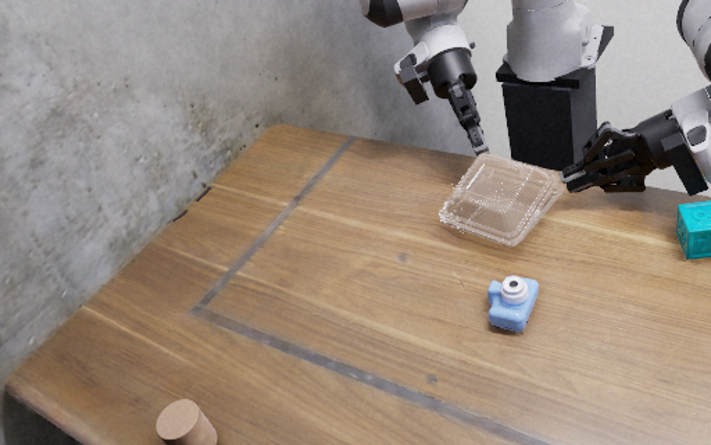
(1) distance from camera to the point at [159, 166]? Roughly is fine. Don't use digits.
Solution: one hundred twenty-four centimetres
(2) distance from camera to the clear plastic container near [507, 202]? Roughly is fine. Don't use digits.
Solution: ninety-five centimetres
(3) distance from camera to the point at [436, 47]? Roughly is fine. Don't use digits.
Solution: one hundred eight centimetres
